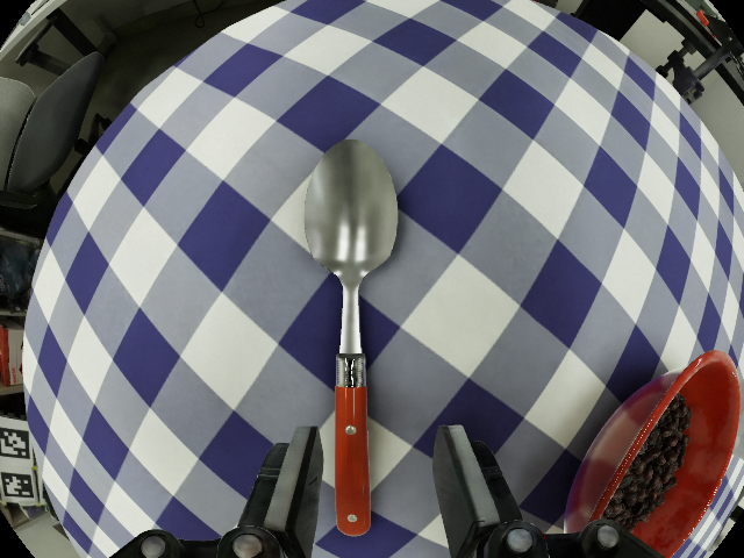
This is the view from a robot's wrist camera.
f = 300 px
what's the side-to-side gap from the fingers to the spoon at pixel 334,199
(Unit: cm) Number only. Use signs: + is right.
-1.9
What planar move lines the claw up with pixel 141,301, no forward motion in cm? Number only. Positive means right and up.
-13.4, +2.5
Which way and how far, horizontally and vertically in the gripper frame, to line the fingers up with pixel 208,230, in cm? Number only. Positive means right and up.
-8.8, +6.2
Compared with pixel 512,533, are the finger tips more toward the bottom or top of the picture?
top
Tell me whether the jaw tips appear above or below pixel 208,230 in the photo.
below
